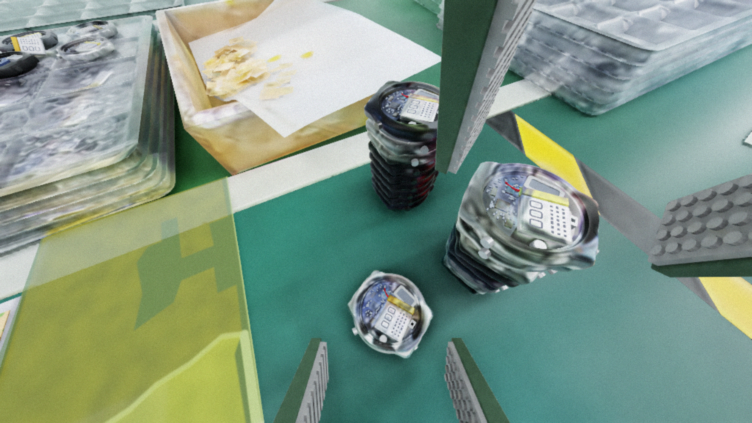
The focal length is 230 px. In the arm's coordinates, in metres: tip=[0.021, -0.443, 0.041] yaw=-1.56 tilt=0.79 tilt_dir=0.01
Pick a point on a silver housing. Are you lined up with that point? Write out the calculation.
Silver housing: pixel (399, 331)
Spot straight below the gripper: (384, 355)
Offset right in the picture ≈ 0.009 m
Offset up in the picture ≈ 0.011 m
Picture right, in the arm's axes = (cos(yaw), sin(yaw)) = (cos(-1.56), sin(-1.56)) = (0.011, -1.000)
Picture up, in the arm's axes = (-sin(yaw), cos(yaw)) = (1.000, 0.011)
Move = offset right × picture right + offset up × picture up = 0.009 × (0.011, -1.000) + 0.011 × (1.000, 0.011) = (0.011, -0.009) m
Goal = tip + move = (0.021, -0.443) + (0.011, -0.009) = (0.032, -0.452) m
Length of the move = √(0.011² + (-0.009)²) = 0.014 m
Lined up (within 0.02 m)? 0.014 < 0.02, so yes
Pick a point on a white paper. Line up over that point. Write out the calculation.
White paper: pixel (337, 33)
Spot straight below the gripper: (384, 355)
Offset right in the picture ≈ -0.047 m
Offset up in the picture ≈ 0.297 m
Picture right, in the arm's axes = (cos(yaw), sin(yaw)) = (cos(-1.56), sin(-1.56)) = (0.011, -1.000)
Picture up, in the arm's axes = (-sin(yaw), cos(yaw)) = (1.000, 0.011)
Move = offset right × picture right + offset up × picture up = -0.047 × (0.011, -1.000) + 0.297 × (1.000, 0.011) = (0.296, 0.050) m
Goal = tip + move = (0.021, -0.443) + (0.296, 0.050) = (0.317, -0.393) m
Length of the move = √(0.296² + 0.050²) = 0.300 m
Lined up before moving (within 0.02 m)? 0.300 ≥ 0.02, so no
